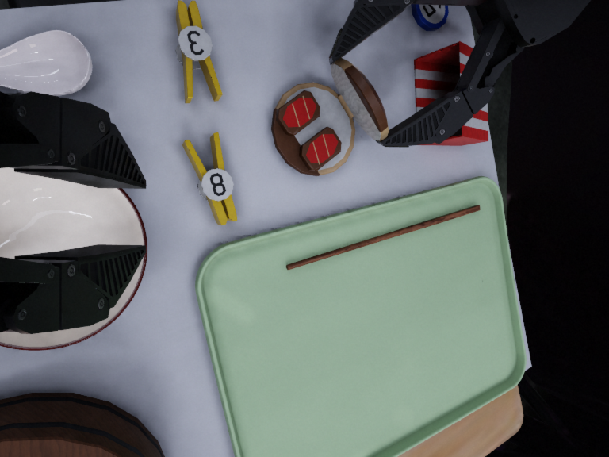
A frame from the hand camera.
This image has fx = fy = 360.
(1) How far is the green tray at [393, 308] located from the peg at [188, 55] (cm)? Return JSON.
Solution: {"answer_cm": 31.2}
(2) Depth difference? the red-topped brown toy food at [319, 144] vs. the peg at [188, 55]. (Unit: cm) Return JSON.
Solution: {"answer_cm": 5.8}
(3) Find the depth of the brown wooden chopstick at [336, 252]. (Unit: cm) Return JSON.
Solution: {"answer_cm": 35.0}
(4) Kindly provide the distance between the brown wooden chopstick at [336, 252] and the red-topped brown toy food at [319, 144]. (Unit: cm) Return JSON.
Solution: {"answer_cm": 10.5}
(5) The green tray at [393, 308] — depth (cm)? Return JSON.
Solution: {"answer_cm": 39.0}
